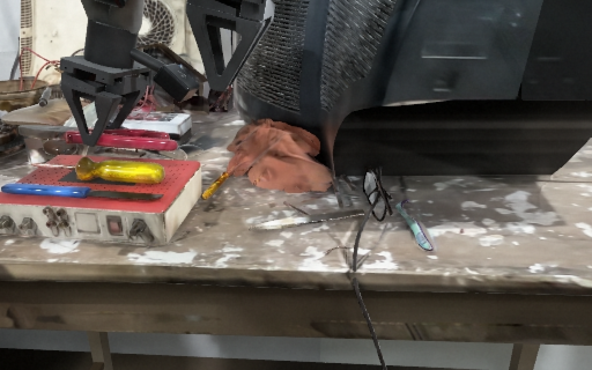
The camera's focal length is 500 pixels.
1. From this vantage point, how far off is the blue handled knife located at (31, 189)?
Around 562 millimeters
2. From this vantage point, how far off is the yellow handled screwdriver located at (156, 170)?
Around 585 millimeters
3. From this vantage point, how far off is the steel tweezers located at (290, 221)?
Around 599 millimeters
4. From this vantage point, how far off is the reddish-brown cloth located at (276, 154)?
Around 726 millimeters
